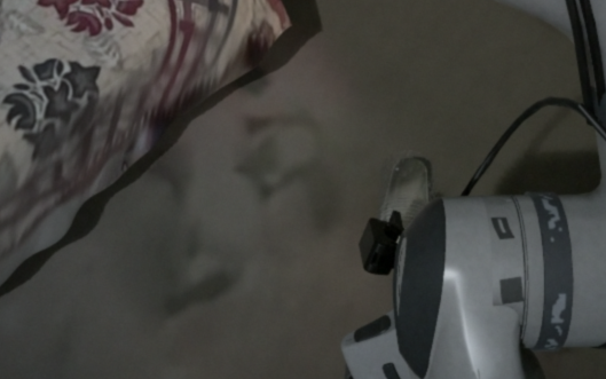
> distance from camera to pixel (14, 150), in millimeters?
884 mm
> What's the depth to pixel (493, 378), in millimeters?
568 mm
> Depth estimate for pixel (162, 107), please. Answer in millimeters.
1004 mm
